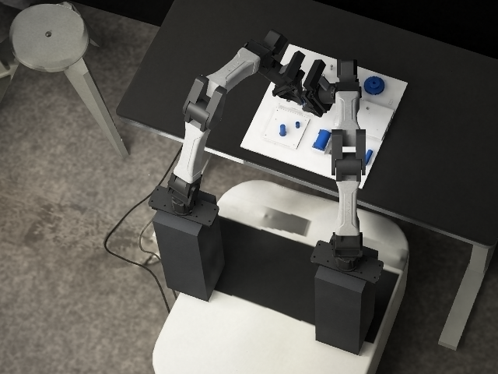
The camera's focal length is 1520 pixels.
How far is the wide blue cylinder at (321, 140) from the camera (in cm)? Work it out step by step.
Actual size ≈ 6.0 cm
Endpoints: (318, 148), (326, 130)
Size in the image = √((326 - 318)² + (148 - 130)²) = 20 px
Distance = focal length · actual size / size in the image = 1520 · 6.0 / 20 = 456.0 cm
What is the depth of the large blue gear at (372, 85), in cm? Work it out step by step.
Actual size ≈ 6.0 cm
Endpoints: (364, 85), (384, 85)
Size in the image = 384 - 364 = 20 px
Distance = focal length · actual size / size in the image = 1520 · 6.0 / 20 = 456.0 cm
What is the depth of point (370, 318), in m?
4.670
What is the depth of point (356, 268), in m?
4.273
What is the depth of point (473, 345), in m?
4.989
